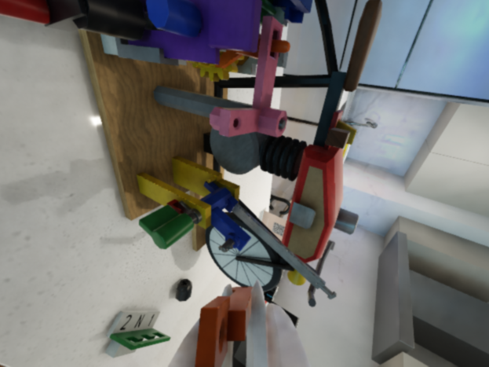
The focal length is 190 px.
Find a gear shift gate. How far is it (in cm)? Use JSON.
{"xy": [123, 325], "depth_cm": 29.1}
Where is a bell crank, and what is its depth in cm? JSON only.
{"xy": [266, 118], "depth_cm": 16.0}
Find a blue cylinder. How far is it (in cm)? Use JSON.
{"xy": [176, 11], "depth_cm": 9.2}
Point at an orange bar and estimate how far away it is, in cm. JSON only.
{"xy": [226, 317], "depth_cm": 6.7}
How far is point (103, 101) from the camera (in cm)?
17.8
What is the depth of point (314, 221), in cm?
22.5
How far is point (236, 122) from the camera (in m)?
0.14
